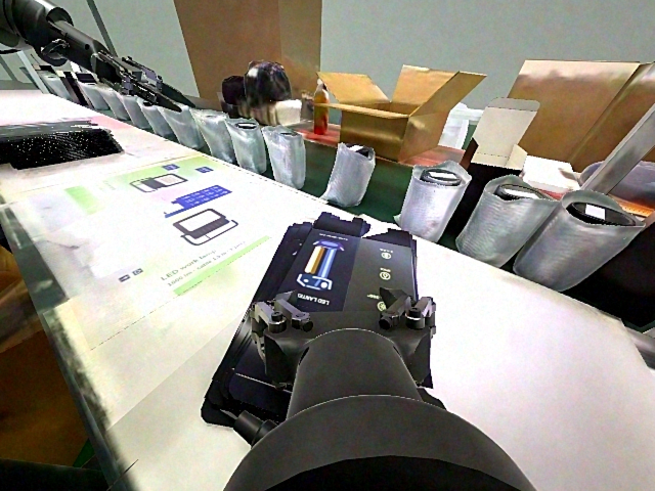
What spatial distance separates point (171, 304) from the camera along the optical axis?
9.85 inches

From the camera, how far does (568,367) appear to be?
0.719 ft

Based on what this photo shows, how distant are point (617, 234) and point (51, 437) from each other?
1355mm

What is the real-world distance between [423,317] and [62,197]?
2.210 ft

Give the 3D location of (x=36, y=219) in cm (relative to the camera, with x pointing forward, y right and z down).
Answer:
(36.1, -50.4, -4.5)

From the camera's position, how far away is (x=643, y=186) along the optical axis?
540mm

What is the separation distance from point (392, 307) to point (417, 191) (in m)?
0.28

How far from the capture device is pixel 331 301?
0.23 meters

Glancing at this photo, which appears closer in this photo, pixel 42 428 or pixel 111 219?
pixel 111 219

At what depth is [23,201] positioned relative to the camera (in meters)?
0.40

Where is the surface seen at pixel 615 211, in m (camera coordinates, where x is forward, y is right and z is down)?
(0.278, 0.384, -0.046)

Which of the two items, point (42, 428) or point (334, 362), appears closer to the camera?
point (334, 362)

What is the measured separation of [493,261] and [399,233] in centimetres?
17.1

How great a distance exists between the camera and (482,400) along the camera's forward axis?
192mm

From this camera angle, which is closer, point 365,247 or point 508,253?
point 365,247

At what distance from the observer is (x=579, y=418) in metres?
0.18

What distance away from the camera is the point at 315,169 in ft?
2.23

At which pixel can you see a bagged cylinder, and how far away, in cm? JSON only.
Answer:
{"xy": [284, 140], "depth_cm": 45.9}
